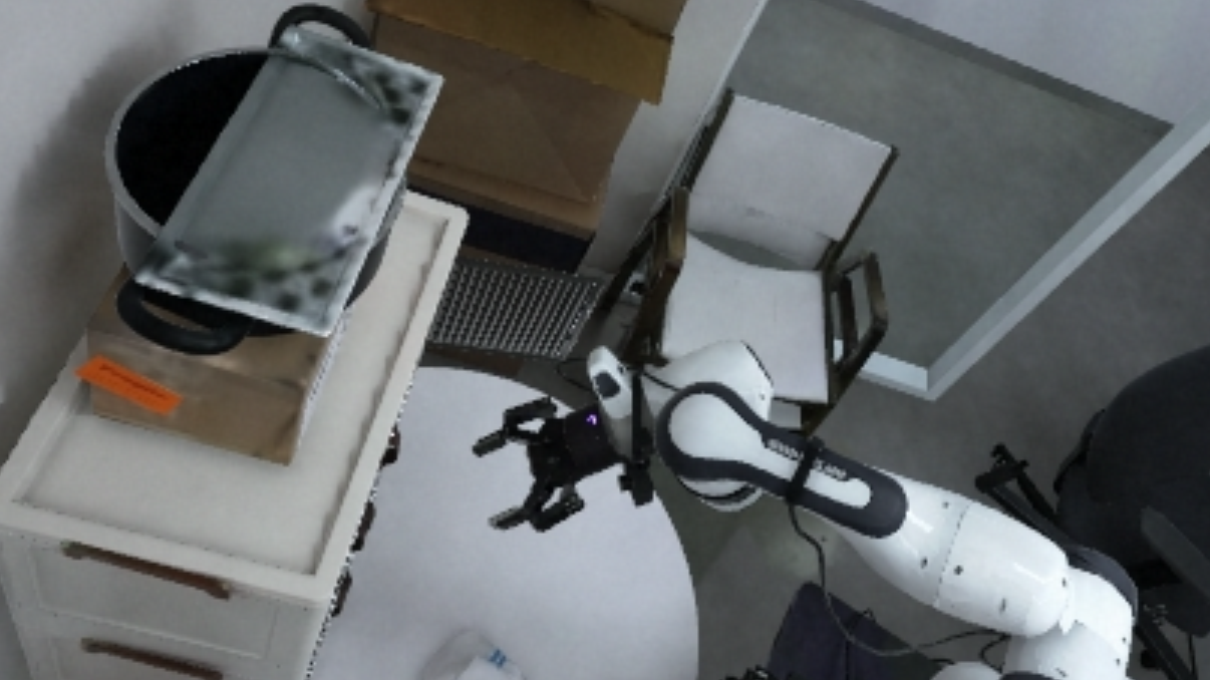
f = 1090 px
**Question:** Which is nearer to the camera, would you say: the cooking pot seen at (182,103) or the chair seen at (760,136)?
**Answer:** The cooking pot.

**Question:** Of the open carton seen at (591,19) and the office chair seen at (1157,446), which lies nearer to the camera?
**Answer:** The open carton.

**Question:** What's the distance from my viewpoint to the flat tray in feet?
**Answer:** 3.0 ft.

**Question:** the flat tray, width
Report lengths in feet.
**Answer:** 0.5 ft.

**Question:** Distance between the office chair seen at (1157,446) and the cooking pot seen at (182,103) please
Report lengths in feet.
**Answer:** 7.2 ft.

